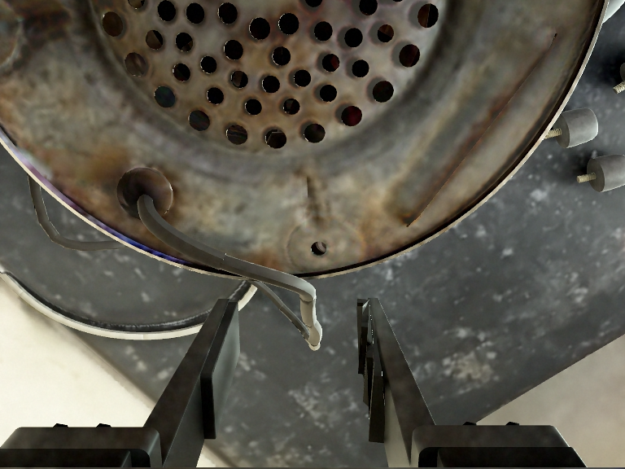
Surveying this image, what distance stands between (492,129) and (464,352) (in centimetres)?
25.1

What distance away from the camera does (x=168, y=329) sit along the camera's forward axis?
360mm

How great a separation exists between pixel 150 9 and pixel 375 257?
3.78 inches

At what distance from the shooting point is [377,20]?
13.8 cm

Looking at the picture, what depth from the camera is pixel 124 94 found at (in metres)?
0.152

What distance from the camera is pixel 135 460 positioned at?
90 millimetres

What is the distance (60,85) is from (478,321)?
299mm

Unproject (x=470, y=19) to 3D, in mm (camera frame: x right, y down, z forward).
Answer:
(43, -58, 141)

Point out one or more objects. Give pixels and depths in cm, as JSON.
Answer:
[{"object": "dark power cord", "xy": [144, 208], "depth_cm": 15.1}, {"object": "rusty perforated base plate", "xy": [439, 116], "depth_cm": 15.0}, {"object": "appliance housing", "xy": [561, 103], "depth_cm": 14.8}]

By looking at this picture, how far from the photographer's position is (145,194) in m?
0.155

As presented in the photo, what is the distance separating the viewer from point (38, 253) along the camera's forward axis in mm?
337

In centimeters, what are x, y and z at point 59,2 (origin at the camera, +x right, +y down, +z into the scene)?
(-6.8, -6.2, 14.0)

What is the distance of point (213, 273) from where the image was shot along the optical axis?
167mm

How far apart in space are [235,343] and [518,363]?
10.64 inches

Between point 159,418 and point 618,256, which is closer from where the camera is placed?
point 159,418

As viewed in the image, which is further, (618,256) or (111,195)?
(618,256)

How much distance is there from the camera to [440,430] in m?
0.094

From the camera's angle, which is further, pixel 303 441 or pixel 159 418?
pixel 303 441
